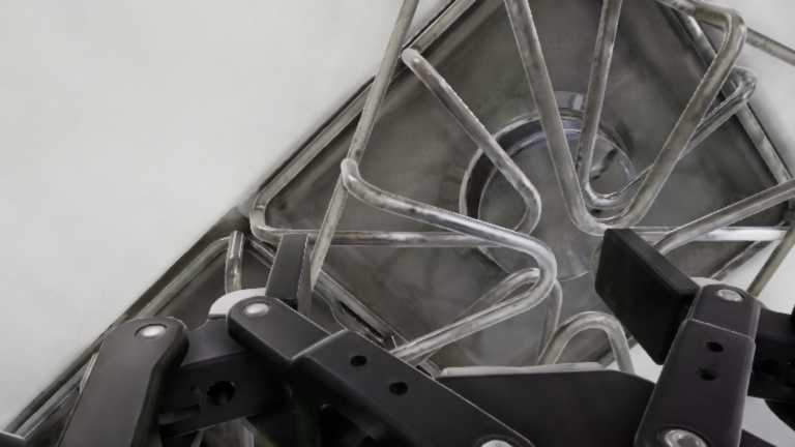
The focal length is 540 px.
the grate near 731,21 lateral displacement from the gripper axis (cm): right: 10.4
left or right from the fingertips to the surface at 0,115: left
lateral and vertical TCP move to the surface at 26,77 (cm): left: 16.5 and up: 3.9
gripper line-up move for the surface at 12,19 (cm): left: 16.4 and up: 6.2
